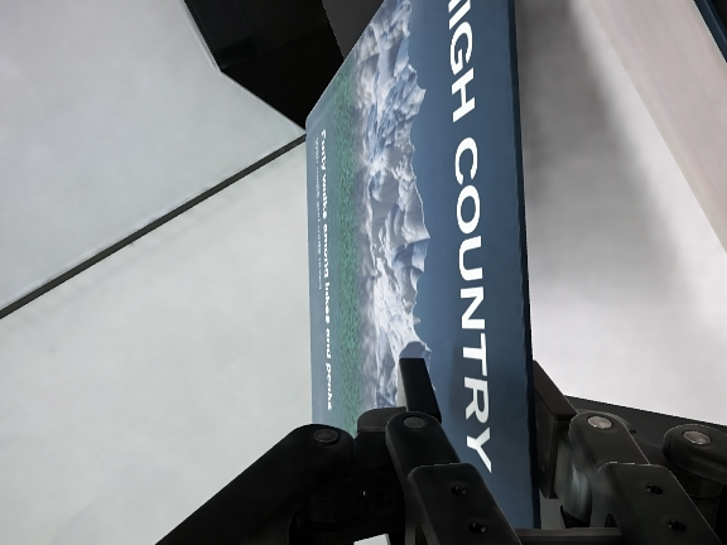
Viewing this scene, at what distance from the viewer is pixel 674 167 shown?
16.6cm

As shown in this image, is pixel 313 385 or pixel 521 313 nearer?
pixel 521 313

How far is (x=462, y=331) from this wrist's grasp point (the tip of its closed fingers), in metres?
0.02

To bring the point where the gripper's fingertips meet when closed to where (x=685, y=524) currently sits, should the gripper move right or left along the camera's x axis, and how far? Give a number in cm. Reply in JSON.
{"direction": "right", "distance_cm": 1.8}

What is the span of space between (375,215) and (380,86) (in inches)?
2.08

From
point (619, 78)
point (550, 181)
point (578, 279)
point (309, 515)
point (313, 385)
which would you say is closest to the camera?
point (309, 515)

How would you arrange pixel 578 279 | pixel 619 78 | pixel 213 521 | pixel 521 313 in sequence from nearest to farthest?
1. pixel 213 521
2. pixel 521 313
3. pixel 619 78
4. pixel 578 279

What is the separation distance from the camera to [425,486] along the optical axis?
9.3cm

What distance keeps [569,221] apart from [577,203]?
11 millimetres

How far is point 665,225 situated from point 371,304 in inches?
4.70

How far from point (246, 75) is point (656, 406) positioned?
0.89m

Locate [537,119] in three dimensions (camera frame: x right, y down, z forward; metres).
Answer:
(0.062, -0.054, 0.202)

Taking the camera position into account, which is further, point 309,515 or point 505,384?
point 505,384

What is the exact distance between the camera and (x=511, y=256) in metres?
0.14

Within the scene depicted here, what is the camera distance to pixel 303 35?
1030 millimetres

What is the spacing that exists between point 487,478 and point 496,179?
0.268ft

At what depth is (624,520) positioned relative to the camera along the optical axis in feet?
0.29

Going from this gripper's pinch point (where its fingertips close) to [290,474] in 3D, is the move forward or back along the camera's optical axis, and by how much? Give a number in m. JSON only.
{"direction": "back", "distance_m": 0.065}

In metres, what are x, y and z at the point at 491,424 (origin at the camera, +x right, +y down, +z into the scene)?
(0.035, 0.041, 0.155)

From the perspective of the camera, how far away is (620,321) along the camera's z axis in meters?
0.23

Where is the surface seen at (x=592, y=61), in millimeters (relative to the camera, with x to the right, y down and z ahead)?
(68, -63, 169)

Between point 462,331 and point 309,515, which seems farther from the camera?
point 462,331

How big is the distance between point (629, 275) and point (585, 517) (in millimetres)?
112

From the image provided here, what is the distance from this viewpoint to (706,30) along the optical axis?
173mm

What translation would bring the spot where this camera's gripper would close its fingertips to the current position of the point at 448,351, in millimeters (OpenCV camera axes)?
(-3, -10, 12)

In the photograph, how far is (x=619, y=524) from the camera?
3.56 inches

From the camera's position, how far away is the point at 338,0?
341 millimetres
